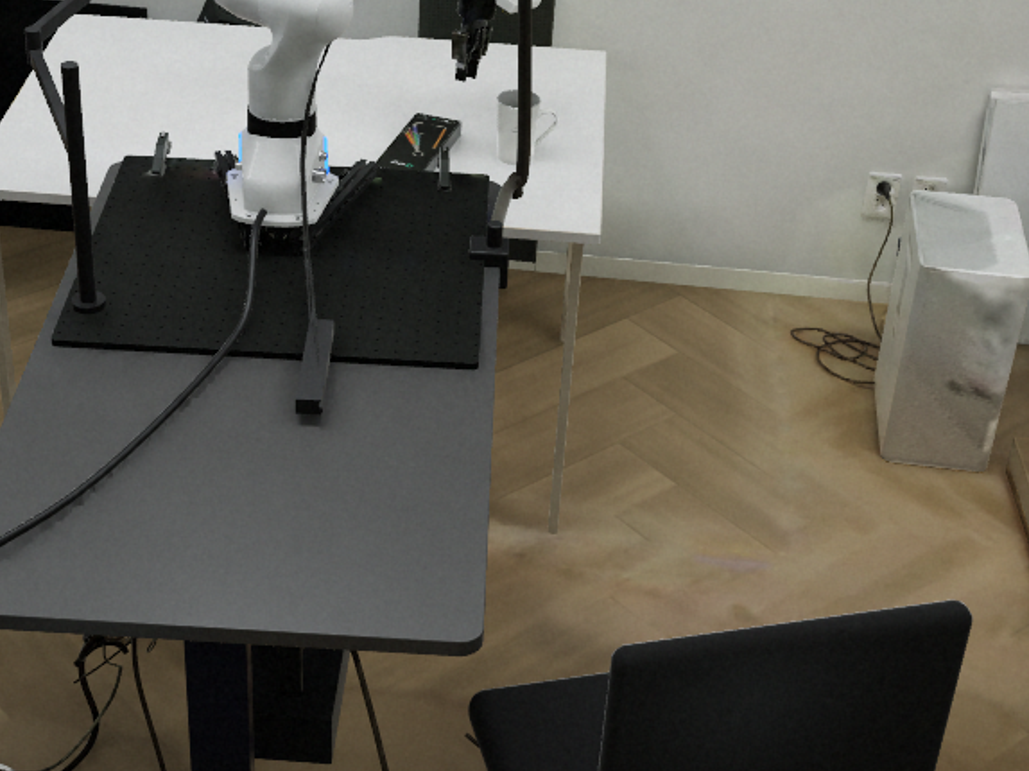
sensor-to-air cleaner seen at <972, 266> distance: 3.92 meters.
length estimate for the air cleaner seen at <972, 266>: 0.60 meters.
